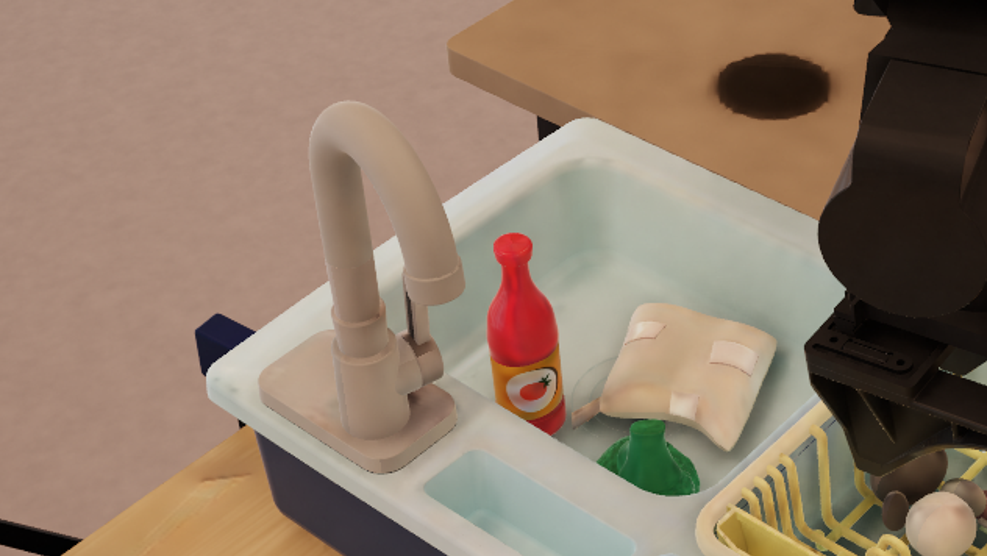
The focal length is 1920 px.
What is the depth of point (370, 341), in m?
0.786
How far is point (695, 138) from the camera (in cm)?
118.7
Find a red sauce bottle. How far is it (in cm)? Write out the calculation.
Pixel: (539, 386)
Endpoints: (487, 338), (558, 331)
Apparent span = sqrt((558 - 487)**2 + (338 - 331)**2) = 71 px
Actual span ~ 3.3 cm
Distance from the camera = focal length * actual span / apparent span = 1920 * 3.3 / 71 = 89.2 cm
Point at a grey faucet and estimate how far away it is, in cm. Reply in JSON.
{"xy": [303, 405], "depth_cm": 83.1}
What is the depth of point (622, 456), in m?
0.853
